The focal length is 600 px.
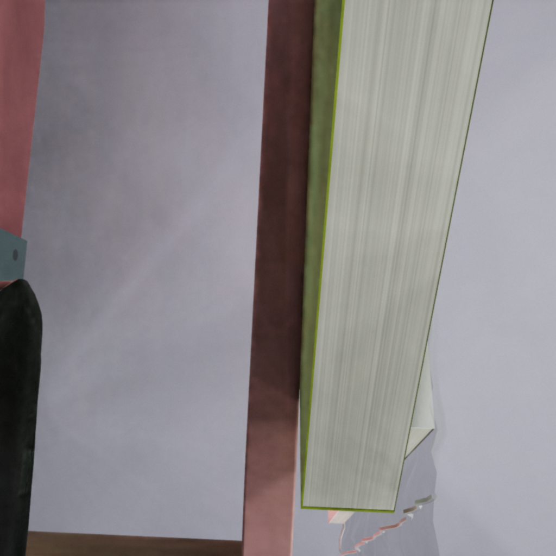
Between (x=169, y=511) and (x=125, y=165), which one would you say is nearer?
(x=125, y=165)

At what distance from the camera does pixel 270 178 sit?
185 mm

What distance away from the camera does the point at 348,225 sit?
0.106 meters

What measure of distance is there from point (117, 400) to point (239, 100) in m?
0.327

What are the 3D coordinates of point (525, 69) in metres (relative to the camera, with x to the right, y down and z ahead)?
(0.206, -0.173, 0.496)

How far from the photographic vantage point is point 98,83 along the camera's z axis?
1.665 feet

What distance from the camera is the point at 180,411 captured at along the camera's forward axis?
0.620m

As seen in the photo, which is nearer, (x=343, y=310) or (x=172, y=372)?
(x=343, y=310)

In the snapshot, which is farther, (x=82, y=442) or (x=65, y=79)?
(x=82, y=442)

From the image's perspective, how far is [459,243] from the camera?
0.550 metres

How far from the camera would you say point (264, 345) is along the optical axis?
6.97 inches

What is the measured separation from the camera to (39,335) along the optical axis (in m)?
0.092

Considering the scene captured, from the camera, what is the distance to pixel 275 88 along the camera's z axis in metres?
0.189

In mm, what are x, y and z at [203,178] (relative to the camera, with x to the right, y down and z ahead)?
(-66, -89, 534)

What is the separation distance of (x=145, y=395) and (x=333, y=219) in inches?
21.46

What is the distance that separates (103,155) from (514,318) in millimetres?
413

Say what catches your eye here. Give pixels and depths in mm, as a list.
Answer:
- pink tiered shelf (278,371): 176 mm

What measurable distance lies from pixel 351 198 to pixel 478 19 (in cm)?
3.3
